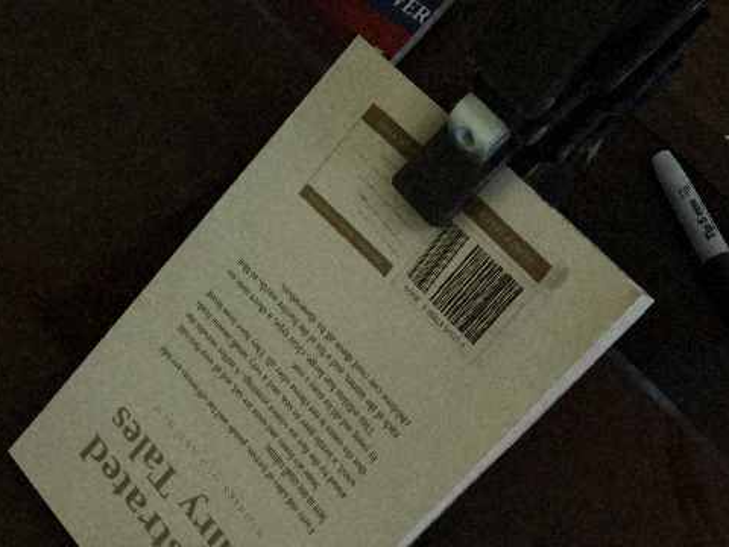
Question: Can you tell if the surface at <211, 532> is more than 50cm away from the camera?
Answer: no

Question: Q: distance between the surface at <201, 438> and the surface at <523, 254>? I need it in centimeters. No need to be exact.
Answer: around 13cm

Question: camera to the surface at <94, 190> distance pls
I need it in centimeters. No need to be exact.
Answer: around 41cm

Question: In the actual world, the surface at <347, 60> is how far from the surface at <211, 532>? I need it in centimeters. No need to be exact.
Answer: around 16cm

Question: whats closer to the camera the surface at <662, 313> or the surface at <523, 254>
Answer: the surface at <523, 254>

Question: I want to know how far the surface at <702, 338> is from the camera. I need it in centimeters. No need to be exact.
Answer: around 64cm

Question: So how far away from us is the surface at <201, 438> in this picture? I need it in centimeters. No need to be exact.
Answer: around 32cm

Question: What is the distance between the camera and the surface at <347, 60>? I need it in centimeters. No need to be exact.
Answer: around 31cm

